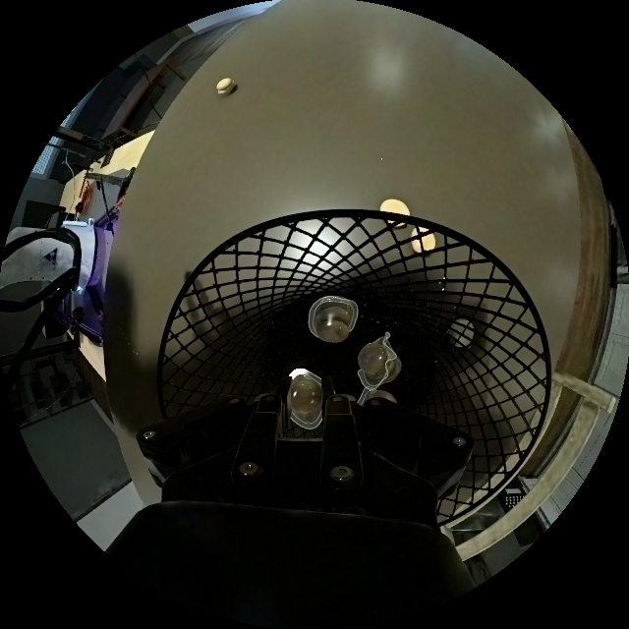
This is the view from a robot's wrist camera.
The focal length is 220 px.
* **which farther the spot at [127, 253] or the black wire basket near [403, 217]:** the spot at [127, 253]
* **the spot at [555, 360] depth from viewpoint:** 131 mm
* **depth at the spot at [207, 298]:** 204 mm
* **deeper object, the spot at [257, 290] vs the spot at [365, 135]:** the spot at [365, 135]
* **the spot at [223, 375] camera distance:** 210 mm
